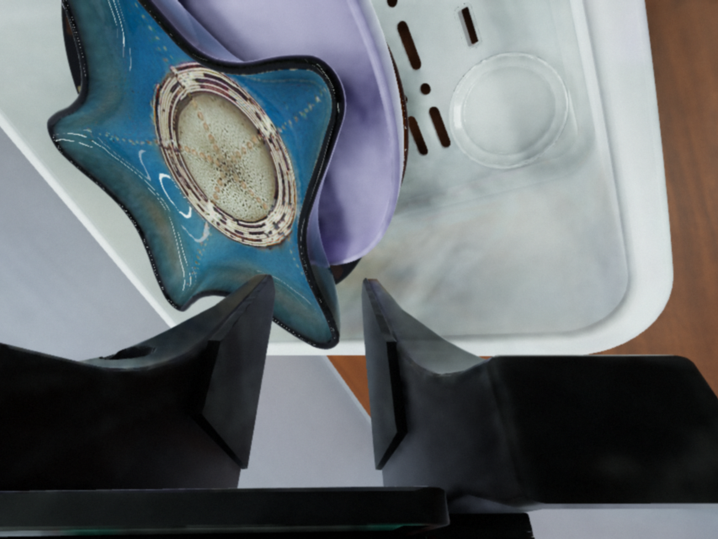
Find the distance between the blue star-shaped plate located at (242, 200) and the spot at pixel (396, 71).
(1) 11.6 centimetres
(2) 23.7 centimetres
(1)
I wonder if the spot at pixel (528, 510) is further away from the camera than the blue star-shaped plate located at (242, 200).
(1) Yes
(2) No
(2)
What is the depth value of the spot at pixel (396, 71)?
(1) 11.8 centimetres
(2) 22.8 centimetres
(2)
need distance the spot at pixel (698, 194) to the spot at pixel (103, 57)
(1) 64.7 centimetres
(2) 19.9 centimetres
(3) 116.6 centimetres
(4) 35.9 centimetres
(4)
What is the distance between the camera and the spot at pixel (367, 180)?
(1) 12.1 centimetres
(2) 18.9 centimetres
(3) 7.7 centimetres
(2)
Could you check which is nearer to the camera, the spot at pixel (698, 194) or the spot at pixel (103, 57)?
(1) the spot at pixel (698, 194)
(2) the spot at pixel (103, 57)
(2)
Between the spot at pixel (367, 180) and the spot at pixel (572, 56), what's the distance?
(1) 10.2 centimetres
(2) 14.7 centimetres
(2)
